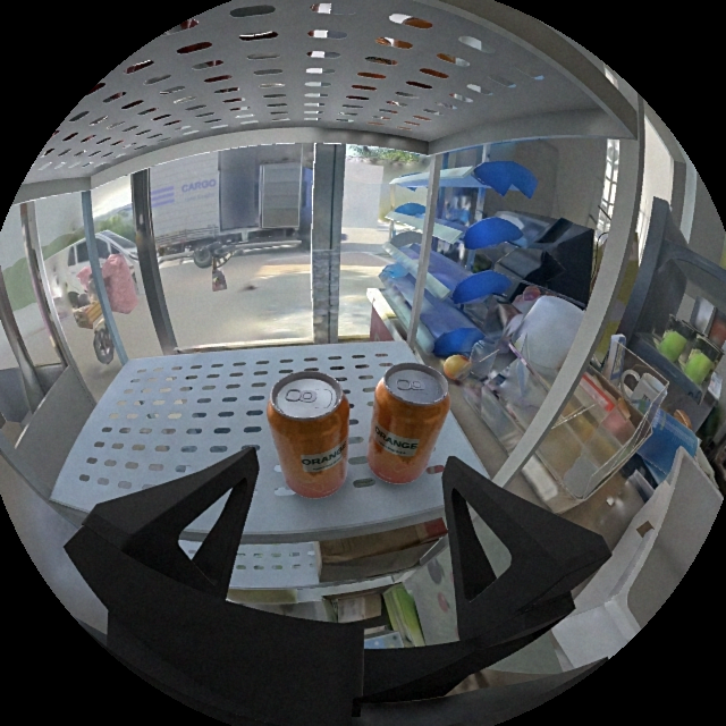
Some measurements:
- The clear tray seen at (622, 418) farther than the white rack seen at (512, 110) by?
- ~7.3 centimetres
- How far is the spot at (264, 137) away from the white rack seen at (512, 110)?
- ~30.6 centimetres
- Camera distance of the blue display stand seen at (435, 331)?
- ~56.7 centimetres
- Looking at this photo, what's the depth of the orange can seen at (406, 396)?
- ~20.1 centimetres
